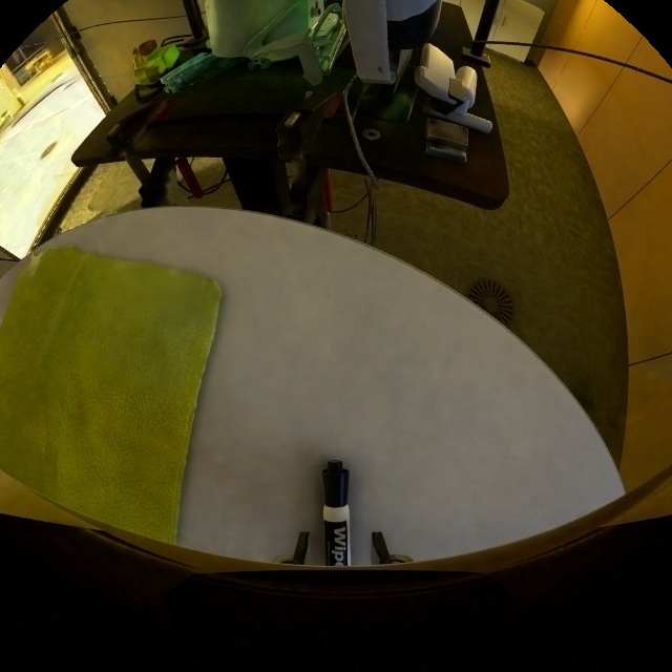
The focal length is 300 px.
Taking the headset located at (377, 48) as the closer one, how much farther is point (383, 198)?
0.954 metres
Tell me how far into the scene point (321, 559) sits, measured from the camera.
0.172 metres
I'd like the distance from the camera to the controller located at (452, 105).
0.224 metres
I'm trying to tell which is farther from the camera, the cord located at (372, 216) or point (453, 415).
The cord located at (372, 216)
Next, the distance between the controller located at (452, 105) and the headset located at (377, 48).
0.110 metres
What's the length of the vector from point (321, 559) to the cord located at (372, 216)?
0.356 metres
